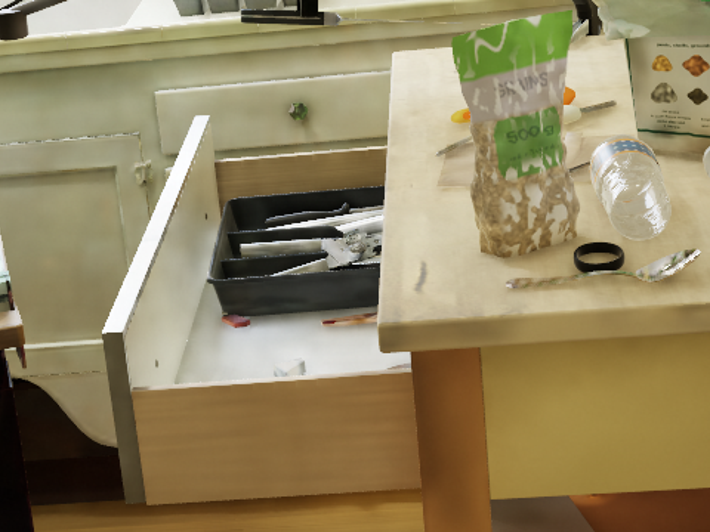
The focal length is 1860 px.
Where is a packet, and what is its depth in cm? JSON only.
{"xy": [533, 147], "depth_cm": 169.5}
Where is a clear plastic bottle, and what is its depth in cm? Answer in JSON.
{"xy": [633, 182], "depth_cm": 170.7}
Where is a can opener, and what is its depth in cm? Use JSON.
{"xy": [346, 250], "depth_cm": 225.0}
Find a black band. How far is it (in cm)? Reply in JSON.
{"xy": [611, 250], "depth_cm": 168.9}
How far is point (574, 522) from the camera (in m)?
2.546
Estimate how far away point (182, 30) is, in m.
2.955
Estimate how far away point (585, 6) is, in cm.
252.8
